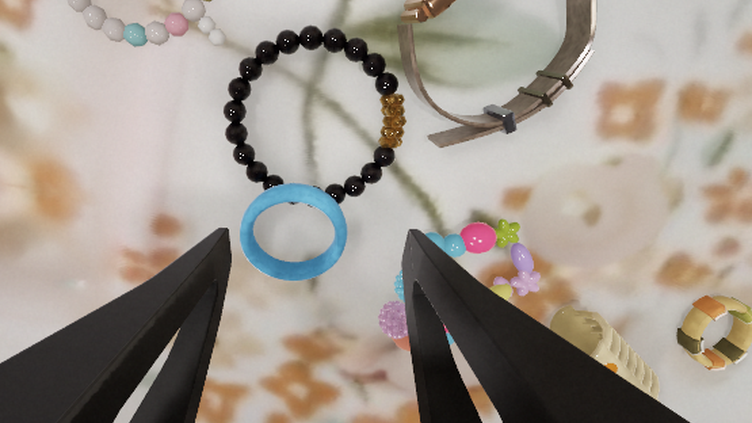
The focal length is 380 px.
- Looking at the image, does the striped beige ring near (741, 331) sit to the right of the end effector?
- yes
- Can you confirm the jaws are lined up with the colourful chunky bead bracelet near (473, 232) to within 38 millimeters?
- no
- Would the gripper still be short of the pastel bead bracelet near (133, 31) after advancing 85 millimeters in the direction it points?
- no
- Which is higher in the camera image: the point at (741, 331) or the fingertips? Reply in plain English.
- The fingertips are higher in the camera image.
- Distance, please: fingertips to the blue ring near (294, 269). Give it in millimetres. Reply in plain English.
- The distance separating the blue ring near (294, 269) from the fingertips is 36 millimeters.
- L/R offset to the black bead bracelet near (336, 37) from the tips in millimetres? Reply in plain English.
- The lateral move that lines the hand up with the black bead bracelet near (336, 37) is 5 millimeters to the right.
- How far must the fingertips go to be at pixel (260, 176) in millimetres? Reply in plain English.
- The gap from the gripper tips to pixel (260, 176) is around 34 millimeters.
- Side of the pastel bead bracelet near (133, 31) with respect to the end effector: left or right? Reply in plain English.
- To center on the pastel bead bracelet near (133, 31), the arm must translate left.
